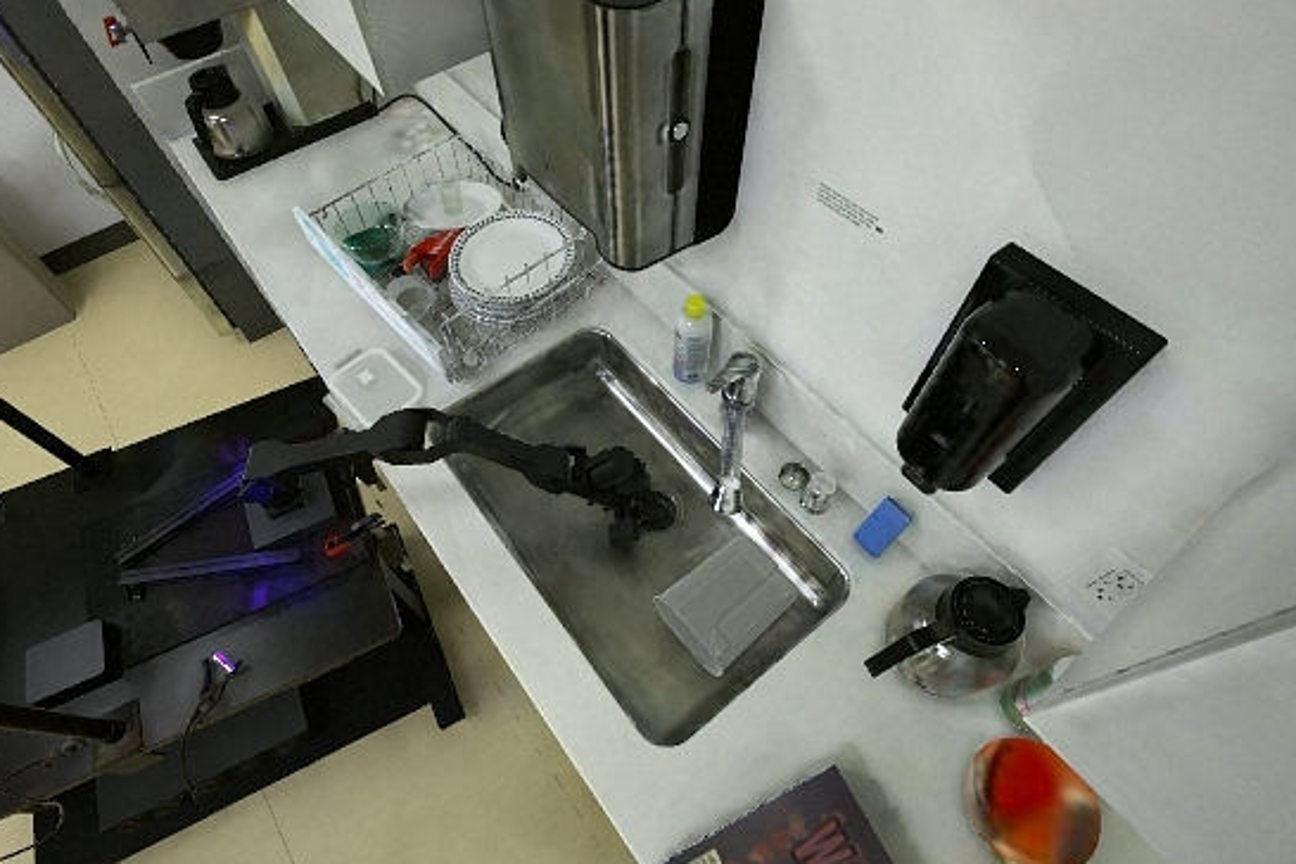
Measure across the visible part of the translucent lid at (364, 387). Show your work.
Actual span ≈ 18.7 cm
Edge pixels: (325, 402), (417, 367)
Apparent span = sqrt((417 - 325)^2 + (402 - 367)^2) = 98 px
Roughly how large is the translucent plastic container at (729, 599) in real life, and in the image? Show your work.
Actual span ≈ 21.8 cm
Edge pixels: (681, 642), (774, 560)
Apparent span = sqrt((774 - 681)^2 + (642 - 560)^2) = 124 px
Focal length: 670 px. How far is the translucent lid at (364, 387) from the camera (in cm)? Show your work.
Depth = focal length * actual span / apparent span = 670 * 18.7 / 98 = 127.8 cm
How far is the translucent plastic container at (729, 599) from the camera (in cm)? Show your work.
Depth = focal length * actual span / apparent span = 670 * 21.8 / 124 = 117.8 cm
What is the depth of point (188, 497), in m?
1.24
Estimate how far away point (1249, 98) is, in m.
0.47
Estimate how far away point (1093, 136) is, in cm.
55.8
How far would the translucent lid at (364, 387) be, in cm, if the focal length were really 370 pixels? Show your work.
Depth = focal length * actual span / apparent span = 370 * 18.7 / 98 = 70.6 cm
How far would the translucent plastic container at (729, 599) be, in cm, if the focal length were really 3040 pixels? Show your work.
Depth = focal length * actual span / apparent span = 3040 * 21.8 / 124 = 534.5 cm
